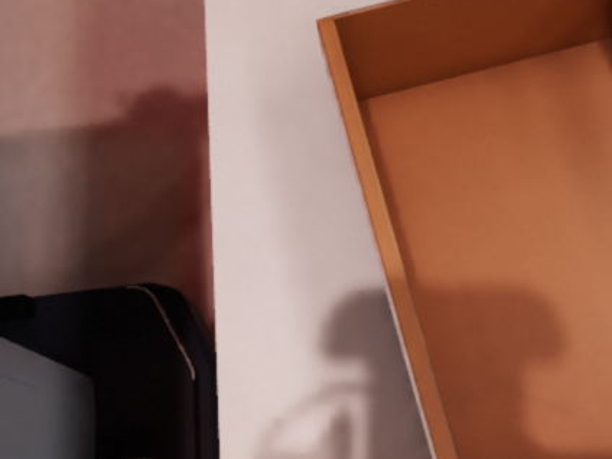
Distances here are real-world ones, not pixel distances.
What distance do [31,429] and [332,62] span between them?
2.164ft

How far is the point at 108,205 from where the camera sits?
1.138m

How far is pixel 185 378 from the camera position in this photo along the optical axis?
34.99 inches

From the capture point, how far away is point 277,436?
246 millimetres

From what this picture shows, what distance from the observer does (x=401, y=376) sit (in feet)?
0.805

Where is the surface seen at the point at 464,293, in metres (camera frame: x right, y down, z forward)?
(0.059, 0.024, 0.244)

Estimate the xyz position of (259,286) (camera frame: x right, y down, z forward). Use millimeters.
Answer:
(-16, 22, 265)

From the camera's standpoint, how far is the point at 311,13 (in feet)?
0.991

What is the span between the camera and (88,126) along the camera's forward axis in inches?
46.93

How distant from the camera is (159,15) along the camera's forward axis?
1.245 meters

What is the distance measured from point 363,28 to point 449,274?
9.4 centimetres

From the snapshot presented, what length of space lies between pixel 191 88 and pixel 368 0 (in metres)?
0.923

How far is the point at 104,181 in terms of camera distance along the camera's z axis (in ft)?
3.785

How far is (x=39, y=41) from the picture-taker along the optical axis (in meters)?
1.264

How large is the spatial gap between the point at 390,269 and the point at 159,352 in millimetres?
758

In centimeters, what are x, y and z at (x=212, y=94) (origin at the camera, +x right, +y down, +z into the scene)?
(-3.8, -5.8, 29.6)
